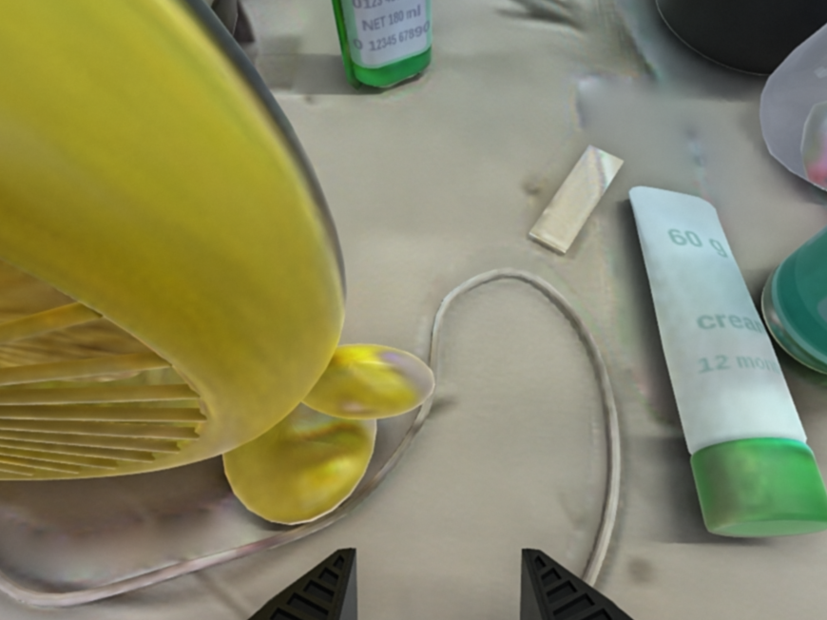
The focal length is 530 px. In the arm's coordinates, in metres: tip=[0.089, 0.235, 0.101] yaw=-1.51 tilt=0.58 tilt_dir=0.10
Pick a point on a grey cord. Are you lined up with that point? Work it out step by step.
Grey cord: at (13, 592)
Spot straight below the gripper: (440, 583)
Offset right in the image ≈ -0.129 m
Offset up in the image ≈ -0.003 m
Image right, in the arm's axes = (cos(yaw), sin(yaw)) = (cos(-1.51), sin(-1.51)) = (0.061, -0.998)
Image up, in the arm's axes = (-sin(yaw), cos(yaw)) = (0.998, 0.061)
Move = offset right * image right + offset up * image up = -0.129 * (0.061, -0.998) + (-0.003) * (0.998, 0.061) = (-0.011, 0.129) m
Target = tip + move = (0.089, 0.235) + (-0.011, 0.129) = (0.078, 0.364) m
Length of the move = sqrt((-0.011)^2 + 0.129^2) = 0.129 m
Lined up (within 0.02 m)? 0.129 >= 0.02, so no
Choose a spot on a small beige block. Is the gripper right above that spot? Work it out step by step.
Small beige block: at (578, 192)
Spot straight below the gripper: (440, 583)
Offset right in the image ≈ 0.060 m
Offset up in the image ≈ 0.147 m
Image right, in the arm's axes = (cos(yaw), sin(yaw)) = (cos(-1.51), sin(-1.51)) = (0.061, -0.998)
Image up, in the arm's axes = (-sin(yaw), cos(yaw)) = (0.998, 0.061)
Move = offset right * image right + offset up * image up = 0.060 * (0.061, -0.998) + 0.147 * (0.998, 0.061) = (0.150, -0.051) m
Target = tip + move = (0.089, 0.235) + (0.150, -0.051) = (0.239, 0.184) m
Length of the move = sqrt(0.150^2 + (-0.051)^2) = 0.158 m
Lined up (within 0.02 m)? 0.158 >= 0.02, so no
